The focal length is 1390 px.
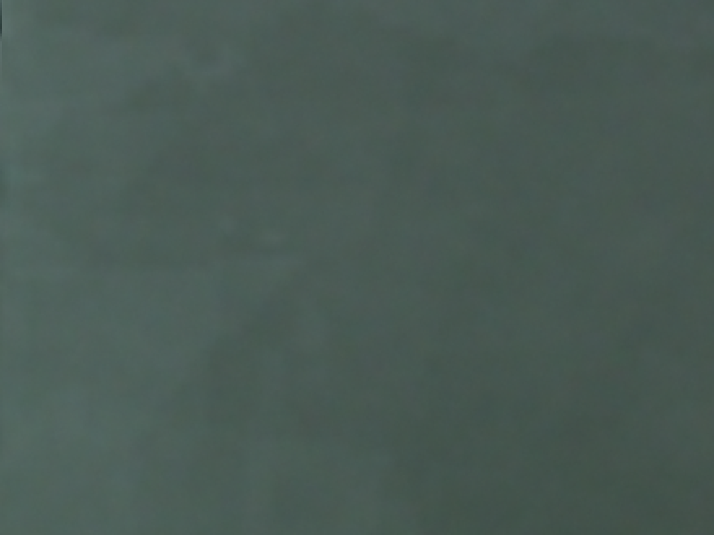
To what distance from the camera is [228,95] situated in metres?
0.30

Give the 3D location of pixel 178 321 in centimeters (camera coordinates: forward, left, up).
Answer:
(31.1, 4.0, -1.2)

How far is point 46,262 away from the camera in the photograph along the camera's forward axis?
0.31 m

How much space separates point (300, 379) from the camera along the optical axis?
0.31m

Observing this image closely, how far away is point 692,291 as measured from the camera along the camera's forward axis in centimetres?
29.3

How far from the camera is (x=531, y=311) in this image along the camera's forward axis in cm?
29.9

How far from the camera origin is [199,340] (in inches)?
12.26

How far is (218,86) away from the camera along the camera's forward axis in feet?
0.97

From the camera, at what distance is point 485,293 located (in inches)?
11.78

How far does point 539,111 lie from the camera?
0.29 metres
